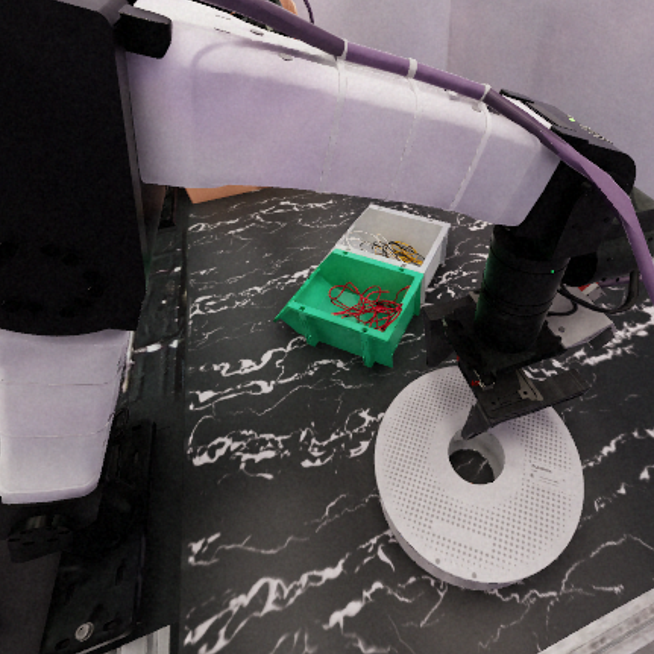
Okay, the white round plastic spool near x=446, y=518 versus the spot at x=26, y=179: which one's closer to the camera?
The spot at x=26, y=179
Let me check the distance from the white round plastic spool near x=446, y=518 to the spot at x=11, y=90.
37.4 centimeters
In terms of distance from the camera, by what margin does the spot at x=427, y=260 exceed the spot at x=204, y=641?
11.9 centimeters
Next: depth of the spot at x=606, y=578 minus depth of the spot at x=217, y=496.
-12.9 centimeters
